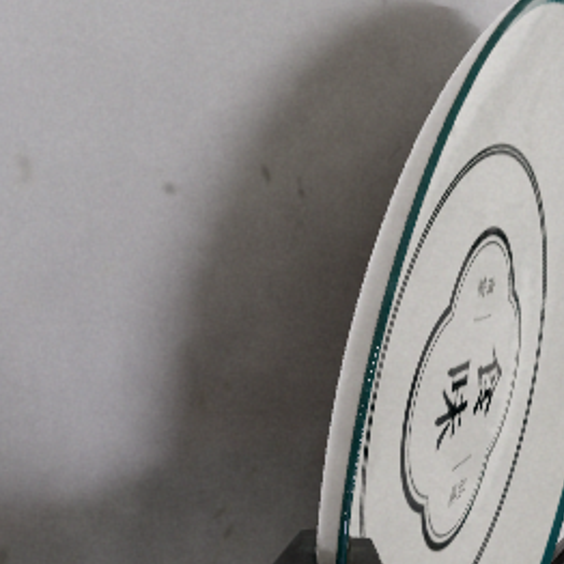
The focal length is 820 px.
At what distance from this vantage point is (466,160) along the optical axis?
16.5cm

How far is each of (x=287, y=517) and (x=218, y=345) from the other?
2.06 inches

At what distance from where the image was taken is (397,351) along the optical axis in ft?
0.50

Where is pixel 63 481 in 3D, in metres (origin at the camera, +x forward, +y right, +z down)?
(0.135, -0.034, 0.032)

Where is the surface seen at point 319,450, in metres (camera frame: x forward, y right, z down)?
(0.193, 0.010, 0.040)

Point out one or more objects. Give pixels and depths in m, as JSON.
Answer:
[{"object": "white plate", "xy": [463, 313], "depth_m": 0.181}]

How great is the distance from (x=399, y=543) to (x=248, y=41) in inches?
4.16

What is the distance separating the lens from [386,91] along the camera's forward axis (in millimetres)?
190

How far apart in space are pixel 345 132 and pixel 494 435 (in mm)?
96

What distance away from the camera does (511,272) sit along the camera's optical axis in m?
0.21

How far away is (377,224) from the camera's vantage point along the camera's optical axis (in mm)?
197

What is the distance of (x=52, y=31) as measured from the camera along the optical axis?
121 millimetres

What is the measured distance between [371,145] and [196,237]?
0.190 ft

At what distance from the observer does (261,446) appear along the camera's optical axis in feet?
0.57

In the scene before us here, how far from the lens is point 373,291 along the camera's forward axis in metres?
0.11
